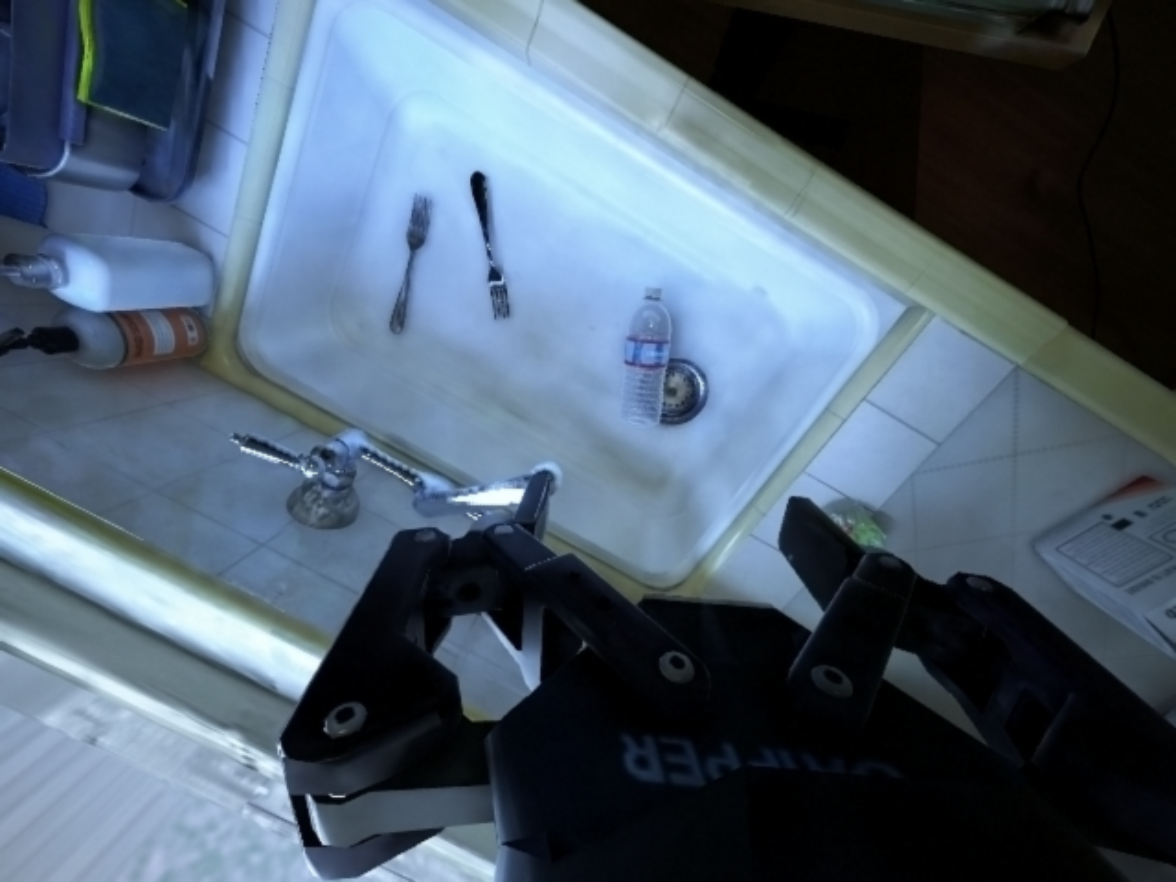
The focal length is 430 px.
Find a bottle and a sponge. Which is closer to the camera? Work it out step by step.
Bottle: at (177, 337), depth ≈ 52.7 cm
Sponge: at (147, 76), depth ≈ 41.1 cm
Depths: 41.1 < 52.7
Answer: sponge
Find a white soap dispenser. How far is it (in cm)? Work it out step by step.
Location: (168, 278)
Opposite edges: (123, 310), (129, 237)
Apparent size = √((129 - 123)² + (310 - 237)²) = 73 px
Actual size ≈ 8.3 cm
Distance = focal length · actual size / apparent size = 430 · 8.3 / 73 = 48.9 cm
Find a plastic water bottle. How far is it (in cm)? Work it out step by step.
Location: (645, 350)
Opposite edges: (637, 426), (653, 298)
Apparent size = √((653 - 637)² + (426 - 298)²) = 129 px
Actual size ≈ 18.9 cm
Distance = focal length · actual size / apparent size = 430 · 18.9 / 129 = 63.0 cm
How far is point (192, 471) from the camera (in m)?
0.45
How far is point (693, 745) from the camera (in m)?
0.07
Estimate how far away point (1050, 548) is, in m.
0.52
